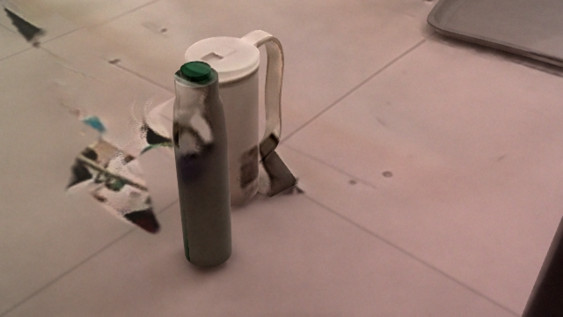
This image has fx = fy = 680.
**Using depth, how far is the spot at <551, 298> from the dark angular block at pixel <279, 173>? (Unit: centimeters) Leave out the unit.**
75.0

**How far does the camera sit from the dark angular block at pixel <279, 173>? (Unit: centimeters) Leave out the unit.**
108.4

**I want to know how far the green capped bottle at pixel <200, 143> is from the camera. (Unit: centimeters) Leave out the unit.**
81.8

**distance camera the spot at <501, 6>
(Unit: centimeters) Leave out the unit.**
163.9

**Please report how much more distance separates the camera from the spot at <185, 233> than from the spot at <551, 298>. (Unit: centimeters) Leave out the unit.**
57.7

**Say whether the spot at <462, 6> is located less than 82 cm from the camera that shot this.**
No.

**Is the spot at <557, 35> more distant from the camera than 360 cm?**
No.

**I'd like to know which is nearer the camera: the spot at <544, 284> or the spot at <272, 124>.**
spot at <544, 284>

